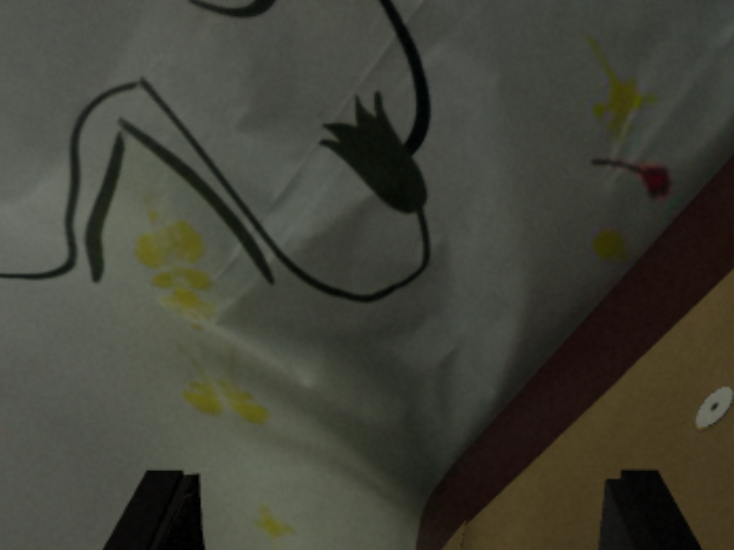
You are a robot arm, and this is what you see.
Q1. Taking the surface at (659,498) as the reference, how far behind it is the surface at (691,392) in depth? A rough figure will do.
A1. 0.29 m

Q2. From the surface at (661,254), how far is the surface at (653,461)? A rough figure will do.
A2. 0.29 m

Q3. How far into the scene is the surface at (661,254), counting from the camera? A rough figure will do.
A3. 0.65 m

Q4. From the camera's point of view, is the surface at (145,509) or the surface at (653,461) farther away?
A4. The surface at (653,461)

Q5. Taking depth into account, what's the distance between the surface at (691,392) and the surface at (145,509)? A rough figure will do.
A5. 0.35 m

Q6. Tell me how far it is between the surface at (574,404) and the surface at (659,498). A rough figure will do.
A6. 0.48 m

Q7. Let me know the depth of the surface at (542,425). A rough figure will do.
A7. 0.62 m

